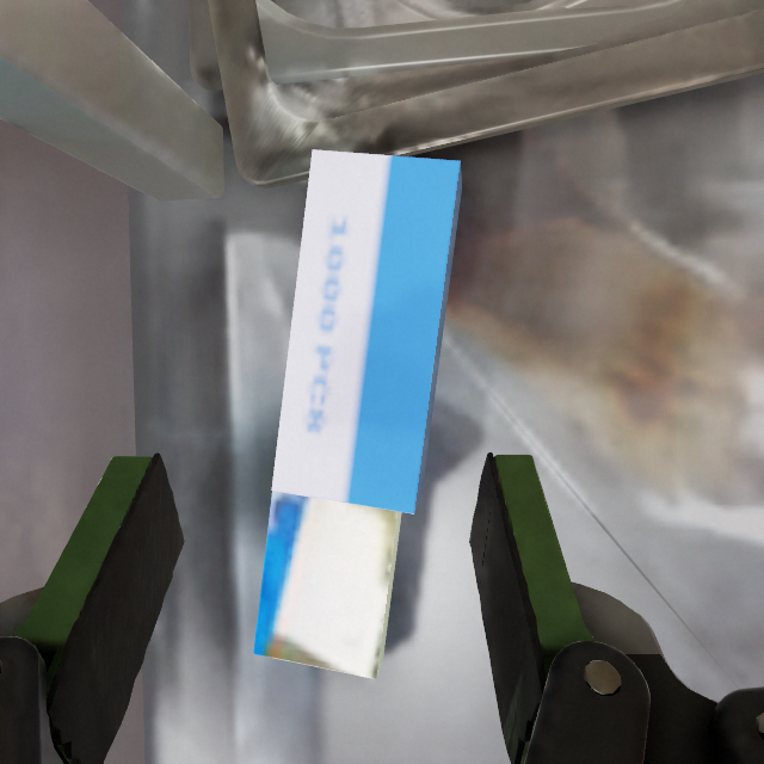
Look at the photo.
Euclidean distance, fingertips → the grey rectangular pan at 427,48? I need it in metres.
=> 0.122
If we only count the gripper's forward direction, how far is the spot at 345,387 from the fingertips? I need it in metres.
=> 0.035
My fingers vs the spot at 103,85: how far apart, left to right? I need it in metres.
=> left 0.045
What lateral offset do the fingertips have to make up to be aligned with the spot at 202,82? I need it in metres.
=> left 0.041
